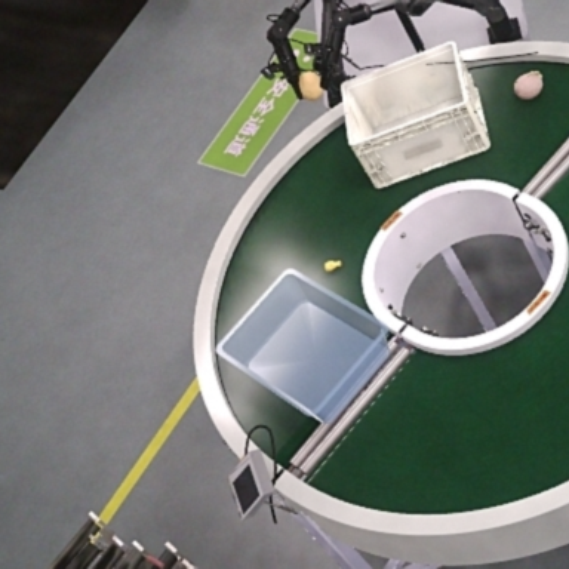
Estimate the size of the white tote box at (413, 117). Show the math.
Actual span ≈ 36.7 cm
Edges: (393, 62), (432, 168)
Span in pixels = √((432 - 393)² + (168 - 62)²) = 113 px
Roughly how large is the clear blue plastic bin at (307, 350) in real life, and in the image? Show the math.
Actual span ≈ 35.3 cm
Edges: (274, 392), (340, 296)
Span in pixels = √((340 - 274)² + (392 - 296)²) = 116 px
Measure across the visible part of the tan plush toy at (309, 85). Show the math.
Actual span ≈ 10.2 cm
Edges: (306, 69), (313, 100)
Span in pixels = √((313 - 306)² + (100 - 69)²) = 32 px
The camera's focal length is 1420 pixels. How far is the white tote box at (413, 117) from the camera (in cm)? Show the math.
Distance from the camera = focal length · actual span / span in pixels = 1420 · 36.7 / 113 = 461.2 cm
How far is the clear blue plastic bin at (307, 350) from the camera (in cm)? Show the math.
Distance from the camera = focal length · actual span / span in pixels = 1420 · 35.3 / 116 = 432.1 cm
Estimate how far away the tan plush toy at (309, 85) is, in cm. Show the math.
Distance from the camera = focal length · actual span / span in pixels = 1420 · 10.2 / 32 = 452.6 cm
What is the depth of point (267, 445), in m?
4.17
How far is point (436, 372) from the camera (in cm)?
408.4
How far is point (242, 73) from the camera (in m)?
6.53
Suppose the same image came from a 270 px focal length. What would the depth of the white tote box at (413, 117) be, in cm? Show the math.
Distance from the camera = focal length · actual span / span in pixels = 270 · 36.7 / 113 = 87.7 cm
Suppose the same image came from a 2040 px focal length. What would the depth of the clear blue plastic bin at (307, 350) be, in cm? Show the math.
Distance from the camera = focal length · actual span / span in pixels = 2040 · 35.3 / 116 = 620.8 cm
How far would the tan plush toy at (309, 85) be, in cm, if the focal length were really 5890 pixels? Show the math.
Distance from the camera = focal length · actual span / span in pixels = 5890 · 10.2 / 32 = 1877.4 cm
